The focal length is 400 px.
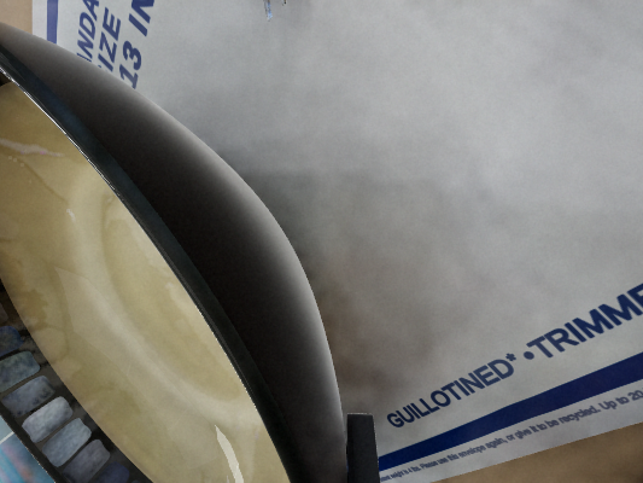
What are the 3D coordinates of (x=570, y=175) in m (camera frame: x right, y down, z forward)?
(0.054, -0.014, 0.085)

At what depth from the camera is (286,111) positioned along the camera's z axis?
0.384ft

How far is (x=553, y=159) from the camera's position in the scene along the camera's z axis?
85 millimetres

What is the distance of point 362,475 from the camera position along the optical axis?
86 mm

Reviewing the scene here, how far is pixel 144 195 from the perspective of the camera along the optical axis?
0.186 feet

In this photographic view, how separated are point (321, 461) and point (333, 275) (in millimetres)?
71

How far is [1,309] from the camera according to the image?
18.4 centimetres

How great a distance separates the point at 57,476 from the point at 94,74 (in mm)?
191

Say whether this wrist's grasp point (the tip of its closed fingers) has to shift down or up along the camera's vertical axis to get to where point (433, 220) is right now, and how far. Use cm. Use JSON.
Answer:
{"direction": "up", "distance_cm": 5.7}

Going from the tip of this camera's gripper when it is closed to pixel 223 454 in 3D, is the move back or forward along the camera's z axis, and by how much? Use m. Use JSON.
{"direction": "forward", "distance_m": 0.063}

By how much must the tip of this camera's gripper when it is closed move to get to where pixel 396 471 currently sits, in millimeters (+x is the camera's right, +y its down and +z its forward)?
(26, 40, 53)

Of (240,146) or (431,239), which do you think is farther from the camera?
(240,146)

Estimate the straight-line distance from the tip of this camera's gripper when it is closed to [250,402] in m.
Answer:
0.07

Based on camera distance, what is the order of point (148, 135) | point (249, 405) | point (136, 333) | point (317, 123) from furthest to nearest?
1. point (136, 333)
2. point (249, 405)
3. point (317, 123)
4. point (148, 135)

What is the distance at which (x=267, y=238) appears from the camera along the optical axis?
8.0 centimetres

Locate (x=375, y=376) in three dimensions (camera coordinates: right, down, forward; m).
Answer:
(0.019, 0.048, 0.142)

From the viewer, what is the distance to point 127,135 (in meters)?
0.06

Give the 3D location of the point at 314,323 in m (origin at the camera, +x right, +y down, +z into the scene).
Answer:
(-0.001, 0.017, 0.084)

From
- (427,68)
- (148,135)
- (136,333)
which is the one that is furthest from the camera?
(136,333)

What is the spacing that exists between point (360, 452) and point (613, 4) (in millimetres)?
103

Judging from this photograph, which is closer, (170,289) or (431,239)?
(431,239)

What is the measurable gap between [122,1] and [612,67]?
0.14 m

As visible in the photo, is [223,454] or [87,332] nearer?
[223,454]

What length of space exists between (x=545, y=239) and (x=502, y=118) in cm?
3.0

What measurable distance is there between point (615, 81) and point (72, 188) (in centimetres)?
17.6

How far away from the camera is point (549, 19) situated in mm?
76

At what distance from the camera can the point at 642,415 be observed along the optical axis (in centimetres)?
9.7
